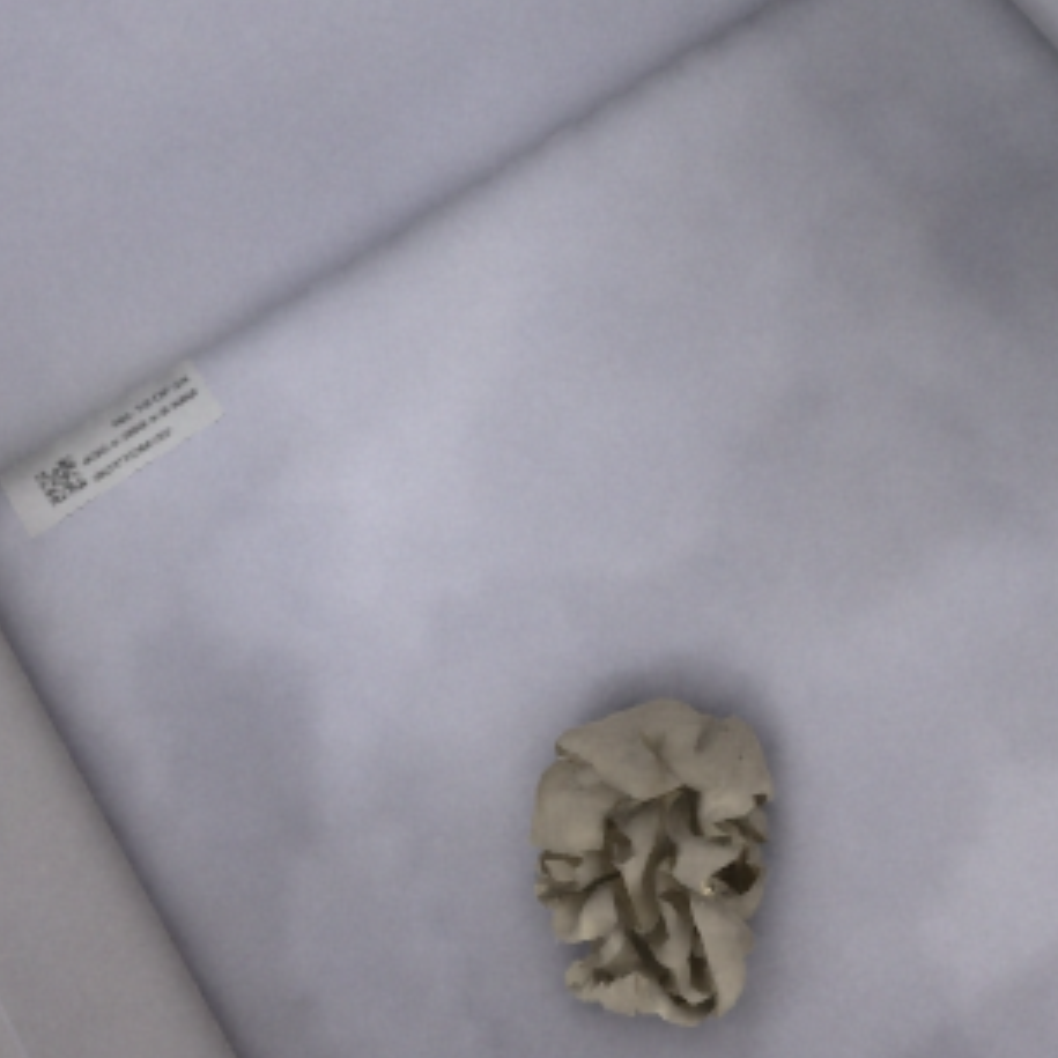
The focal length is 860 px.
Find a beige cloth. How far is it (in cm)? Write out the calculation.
Position in the image: (678, 882)
Edge pixels: (625, 1012), (669, 700)
Apparent size = √((669 − 625)² + (1012 − 700)²) = 315 px
Physical size ≈ 8.5 cm
Distance from the camera = focal length × physical size ÷ apparent size = 860 × 8.5 ÷ 315 = 23.2 cm
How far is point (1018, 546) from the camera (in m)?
0.275
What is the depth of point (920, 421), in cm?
28.3
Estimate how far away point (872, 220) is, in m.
0.297
